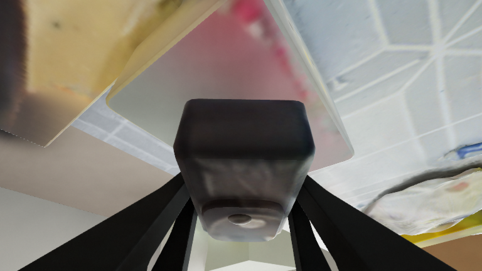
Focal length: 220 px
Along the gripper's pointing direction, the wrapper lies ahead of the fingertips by 5 inches.
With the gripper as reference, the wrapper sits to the right.
